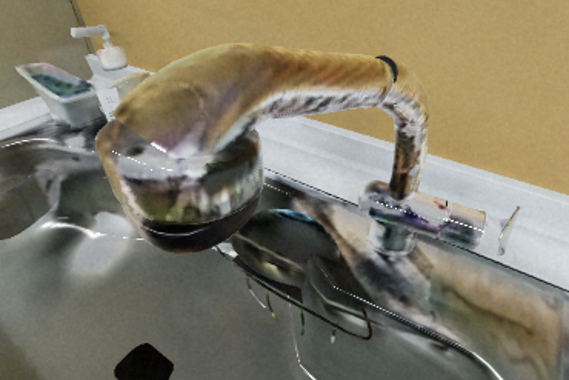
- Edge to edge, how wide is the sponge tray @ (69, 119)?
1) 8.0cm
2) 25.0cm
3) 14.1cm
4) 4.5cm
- 1
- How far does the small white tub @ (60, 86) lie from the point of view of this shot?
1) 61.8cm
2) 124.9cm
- 1
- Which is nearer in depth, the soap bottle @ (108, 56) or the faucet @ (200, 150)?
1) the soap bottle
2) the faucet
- 2
